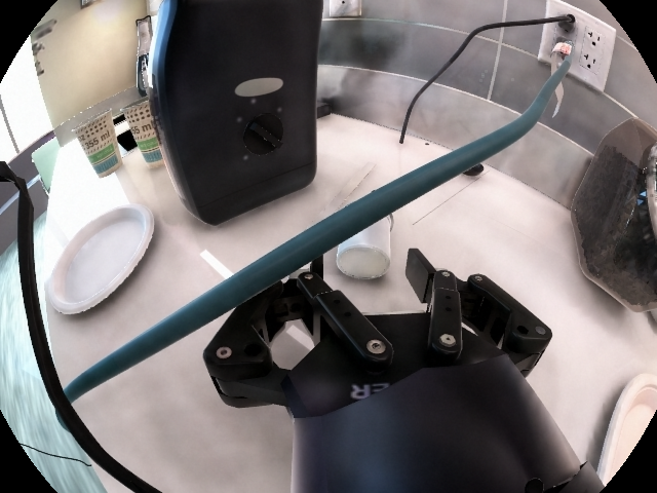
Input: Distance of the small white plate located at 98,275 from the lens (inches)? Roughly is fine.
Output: ~7in.
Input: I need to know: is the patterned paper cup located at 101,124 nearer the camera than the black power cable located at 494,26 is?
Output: No.
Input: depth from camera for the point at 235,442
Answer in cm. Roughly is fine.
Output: ~11cm.
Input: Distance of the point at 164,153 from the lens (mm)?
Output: ~173mm.
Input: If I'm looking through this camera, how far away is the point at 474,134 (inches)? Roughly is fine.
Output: ~13in.
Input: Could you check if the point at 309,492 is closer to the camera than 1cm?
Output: No.
